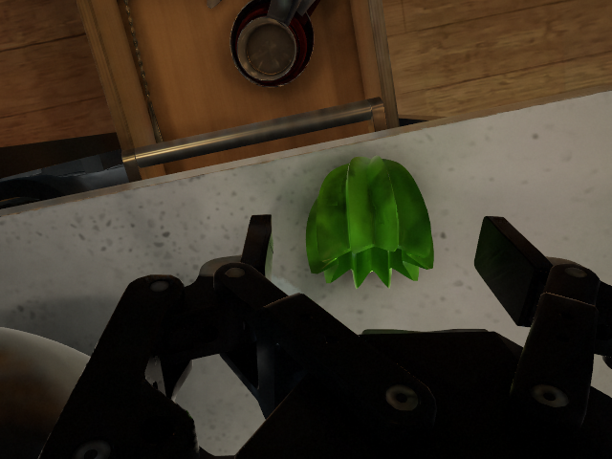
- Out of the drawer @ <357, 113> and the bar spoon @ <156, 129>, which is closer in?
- the drawer
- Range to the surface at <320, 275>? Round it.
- approx. 24 centimeters
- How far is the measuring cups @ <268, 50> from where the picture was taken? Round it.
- approx. 47 centimeters
